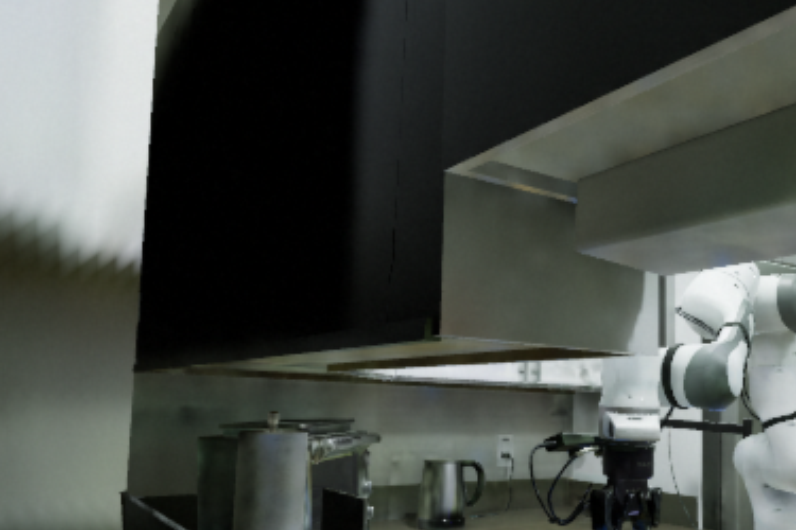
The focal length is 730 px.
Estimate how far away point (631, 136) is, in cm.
64.4
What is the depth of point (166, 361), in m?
1.60
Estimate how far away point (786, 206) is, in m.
0.57
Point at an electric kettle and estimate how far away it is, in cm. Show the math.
Location: (438, 482)
Endpoints: (420, 488), (483, 488)
Size in the image = 483 - 420 = 63 px
Actual size ≈ 18.5 cm
Distance = focal length · actual size / size in the image = 730 · 18.5 / 63 = 214.4 cm
